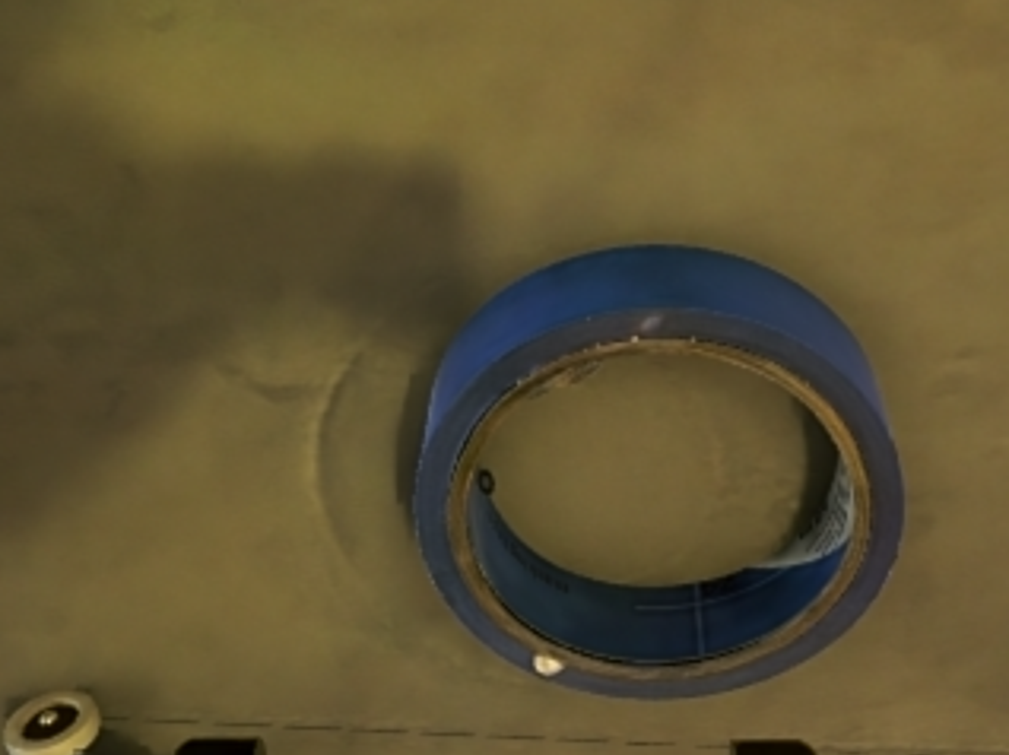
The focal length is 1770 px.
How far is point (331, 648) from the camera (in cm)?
39.3
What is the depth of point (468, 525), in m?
0.347
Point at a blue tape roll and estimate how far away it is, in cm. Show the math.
Position in the image: (677, 280)
Edge pixels: (419, 472), (901, 472)
Size in pixels = 901 - 419 = 482 px
Real size ≈ 9.2 cm
Depth = focal length × real size / size in pixels = 1770 × 9.2 / 482 = 33.8 cm
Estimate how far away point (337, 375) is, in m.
0.358
